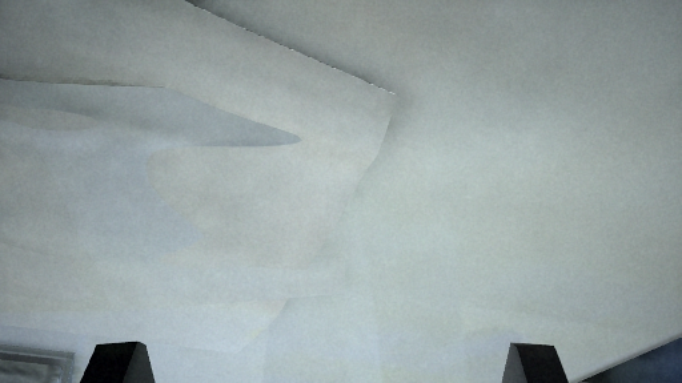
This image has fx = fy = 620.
Prompt: Work out whether the point at (13, 166) or the point at (195, 267) is the more distant one.
[A] the point at (13, 166)
[B] the point at (195, 267)
Response: B

Prompt: How far from the camera would you say the point at (473, 97) is?
[A] 24.2 cm
[B] 47.0 cm
[C] 12.4 cm
[D] 91.4 cm
Response: C

Prompt: The point at (233, 177) and the point at (398, 323): which one is nearer to the camera?
[A] the point at (233, 177)
[B] the point at (398, 323)
Response: A

Prompt: Along the viewing direction, how far away is the point at (229, 166)?
[A] 14.0 cm
[B] 6.7 cm
Response: A

Prompt: Checking: how far is the point at (271, 162) from my camera right now?
[A] 13.9 cm
[B] 3.4 cm
[C] 5.5 cm
[D] 8.7 cm
Response: A

Prompt: Compute the norm of the vector from the point at (398, 323) to the point at (233, 177).
[A] 10.4 cm
[B] 22.5 cm
Response: A

Prompt: The point at (13, 166) is how far from the point at (195, 267)?
[A] 1.4 cm
[B] 2.9 cm
[C] 5.9 cm
[D] 0.7 cm
Response: C

